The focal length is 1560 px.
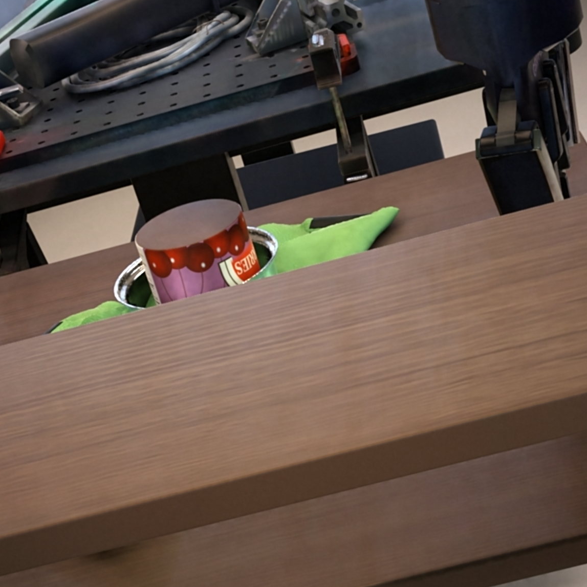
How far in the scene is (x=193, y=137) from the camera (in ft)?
3.598

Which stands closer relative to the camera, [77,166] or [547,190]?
[547,190]

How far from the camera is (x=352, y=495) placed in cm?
72.1

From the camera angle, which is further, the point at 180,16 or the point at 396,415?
the point at 180,16

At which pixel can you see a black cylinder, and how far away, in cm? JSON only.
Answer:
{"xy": [68, 45], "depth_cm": 118.8}

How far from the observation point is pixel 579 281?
573 millimetres

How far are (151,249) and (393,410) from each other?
0.371 metres

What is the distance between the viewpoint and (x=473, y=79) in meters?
1.086

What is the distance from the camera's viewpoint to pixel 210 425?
0.553 meters

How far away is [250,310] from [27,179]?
0.526m

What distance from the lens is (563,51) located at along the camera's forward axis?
86.1 centimetres

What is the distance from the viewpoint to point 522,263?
0.598m

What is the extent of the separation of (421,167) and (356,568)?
436mm

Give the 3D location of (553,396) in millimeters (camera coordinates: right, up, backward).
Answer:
(85, -34, -510)

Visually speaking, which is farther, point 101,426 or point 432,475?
point 432,475

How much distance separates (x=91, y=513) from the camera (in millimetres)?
523

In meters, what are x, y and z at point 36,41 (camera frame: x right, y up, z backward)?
(-0.194, 0.190, -1.178)

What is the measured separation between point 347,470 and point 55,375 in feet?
0.508
